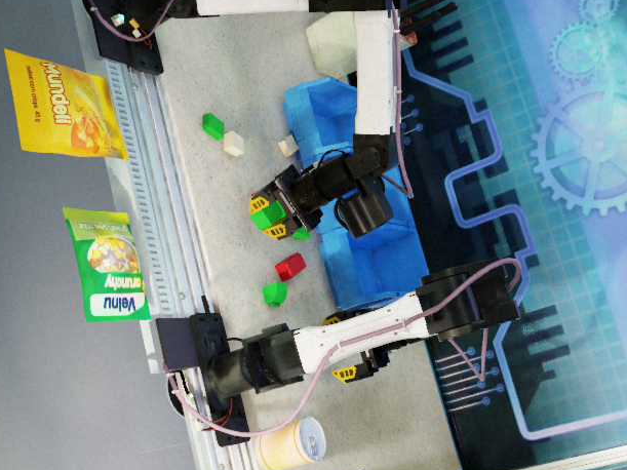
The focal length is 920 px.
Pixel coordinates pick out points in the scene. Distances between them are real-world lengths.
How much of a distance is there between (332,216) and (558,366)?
1.921 ft

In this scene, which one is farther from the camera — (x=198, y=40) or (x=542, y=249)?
(x=542, y=249)

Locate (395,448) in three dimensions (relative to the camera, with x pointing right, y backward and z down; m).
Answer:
(0.158, -1.780, 0.410)

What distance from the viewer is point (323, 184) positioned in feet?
4.65

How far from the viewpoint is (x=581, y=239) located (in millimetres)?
1913

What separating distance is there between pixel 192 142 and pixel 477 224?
0.75 m

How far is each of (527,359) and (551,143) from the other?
1.514 ft

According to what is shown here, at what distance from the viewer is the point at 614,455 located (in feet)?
5.98

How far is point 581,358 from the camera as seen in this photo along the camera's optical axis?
1898 millimetres

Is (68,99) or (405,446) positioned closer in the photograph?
(68,99)

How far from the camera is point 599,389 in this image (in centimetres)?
187.5

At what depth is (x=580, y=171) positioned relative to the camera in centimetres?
192.2

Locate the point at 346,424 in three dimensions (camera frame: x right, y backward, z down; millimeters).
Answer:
(59, -1665, 340)

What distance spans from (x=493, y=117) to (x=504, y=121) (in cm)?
2.8

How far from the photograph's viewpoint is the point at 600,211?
1896 mm

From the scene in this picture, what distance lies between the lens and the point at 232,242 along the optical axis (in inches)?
61.49

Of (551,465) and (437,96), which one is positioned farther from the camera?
(437,96)

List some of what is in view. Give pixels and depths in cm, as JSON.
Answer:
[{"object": "yellow snack bag", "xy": [79, 117], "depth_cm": 129.2}, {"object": "red toy brick", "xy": [288, 270], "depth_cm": 163.8}, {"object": "green toy brick", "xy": [273, 211], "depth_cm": 152.4}, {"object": "drink can", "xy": [286, 442], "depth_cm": 139.3}]
